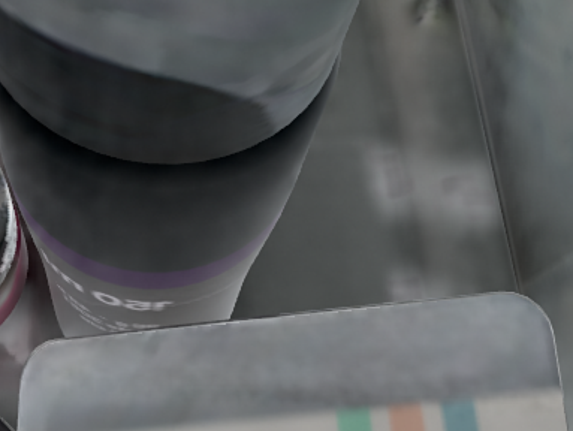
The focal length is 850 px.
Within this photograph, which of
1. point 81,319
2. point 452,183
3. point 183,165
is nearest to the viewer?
point 183,165

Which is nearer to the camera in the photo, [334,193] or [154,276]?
[154,276]

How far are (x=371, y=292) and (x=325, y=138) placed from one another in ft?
0.158

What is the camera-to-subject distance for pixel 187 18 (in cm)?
7.3

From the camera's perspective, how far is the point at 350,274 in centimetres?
23.8

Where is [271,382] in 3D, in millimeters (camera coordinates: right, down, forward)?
(-2, 27, 137)

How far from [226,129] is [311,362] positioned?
0.057 meters

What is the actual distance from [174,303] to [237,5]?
0.085m

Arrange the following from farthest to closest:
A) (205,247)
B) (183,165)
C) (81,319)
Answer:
(81,319), (205,247), (183,165)

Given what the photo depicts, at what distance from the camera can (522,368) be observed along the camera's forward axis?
13.7cm

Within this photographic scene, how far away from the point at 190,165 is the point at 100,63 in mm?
23

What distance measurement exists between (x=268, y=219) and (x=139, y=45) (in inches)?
2.30

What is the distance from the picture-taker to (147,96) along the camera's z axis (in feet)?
0.276

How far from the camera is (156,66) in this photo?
7.9cm

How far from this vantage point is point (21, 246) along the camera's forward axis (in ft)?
0.675

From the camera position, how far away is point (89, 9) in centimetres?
7.2

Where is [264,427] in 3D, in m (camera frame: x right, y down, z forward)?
(-0.004, 0.034, 0.135)

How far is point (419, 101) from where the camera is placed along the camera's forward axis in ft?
0.813

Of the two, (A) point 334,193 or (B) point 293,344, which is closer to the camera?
(B) point 293,344

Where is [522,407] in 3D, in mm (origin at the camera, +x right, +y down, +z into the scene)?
(37, 30, 135)

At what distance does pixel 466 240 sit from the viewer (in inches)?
9.04

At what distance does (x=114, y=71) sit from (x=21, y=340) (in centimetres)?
15.1

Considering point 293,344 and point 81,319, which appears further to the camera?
point 81,319
